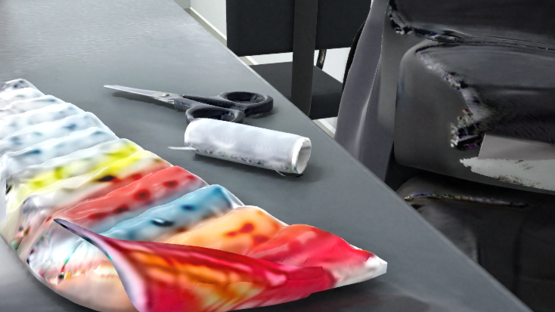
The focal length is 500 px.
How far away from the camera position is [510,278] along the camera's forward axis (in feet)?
1.222

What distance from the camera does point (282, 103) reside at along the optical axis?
0.305m

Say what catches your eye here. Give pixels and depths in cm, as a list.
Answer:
- white thread spool (235, 138): 21.9 cm
- black handled scissors (212, 110): 27.7 cm

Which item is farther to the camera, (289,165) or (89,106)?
(89,106)

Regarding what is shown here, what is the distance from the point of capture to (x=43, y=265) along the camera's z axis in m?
0.144

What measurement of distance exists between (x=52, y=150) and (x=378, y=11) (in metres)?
0.416

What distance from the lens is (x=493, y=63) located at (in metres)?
0.311

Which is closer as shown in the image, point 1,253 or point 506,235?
point 1,253

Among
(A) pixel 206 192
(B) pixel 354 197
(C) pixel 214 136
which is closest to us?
(A) pixel 206 192

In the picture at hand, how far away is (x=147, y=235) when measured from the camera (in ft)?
0.471

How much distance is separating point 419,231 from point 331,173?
53 mm

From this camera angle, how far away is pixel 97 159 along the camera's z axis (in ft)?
0.614

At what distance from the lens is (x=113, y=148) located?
0.195 metres

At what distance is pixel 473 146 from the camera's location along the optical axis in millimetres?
340

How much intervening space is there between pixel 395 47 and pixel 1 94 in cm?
27.3

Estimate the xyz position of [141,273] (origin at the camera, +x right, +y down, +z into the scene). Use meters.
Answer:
(-0.031, 0.027, 0.113)

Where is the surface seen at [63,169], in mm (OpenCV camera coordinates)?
(-77, 5, 179)

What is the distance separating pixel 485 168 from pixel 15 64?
363 mm
